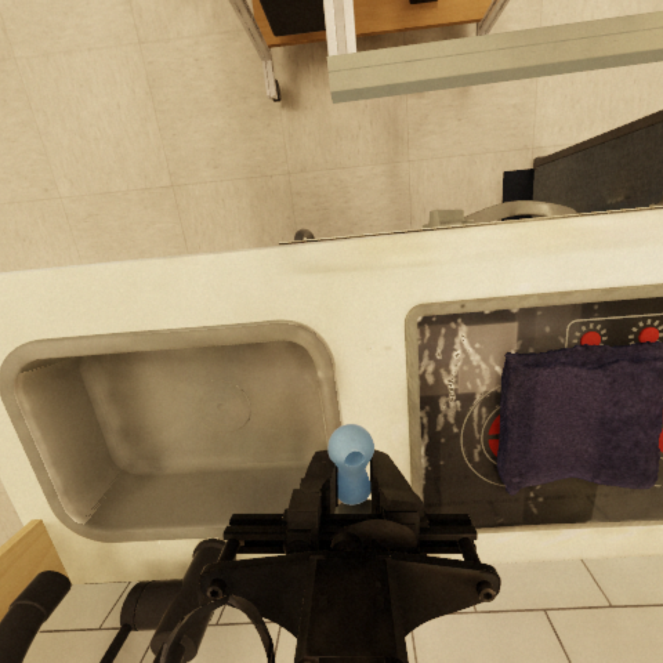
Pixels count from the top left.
<question>What left-right and up-down translation of the end effector aligns it with the black cylinder at (125, 629), leaving depth alone? Answer in centimetres.</question>
<answer>Move the gripper 15.7 cm left and 13.9 cm down.</answer>
<question>How far do the fingertips need to slide left or right to match up with the purple cloth at (562, 433)? Answer in centimetres.</question>
<answer>Maybe 14.1 cm right.</answer>
<question>How far forward, along the gripper's axis, is the black cylinder at (125, 629) from the tips of the jaws? Answer in centimetres.</question>
<answer>About 2.4 cm.</answer>
<question>How far forward of the tool tip is the purple cloth at (562, 433), along the tool axis? Answer in centimetres.</question>
<answer>4.0 cm in the pointing direction.</answer>
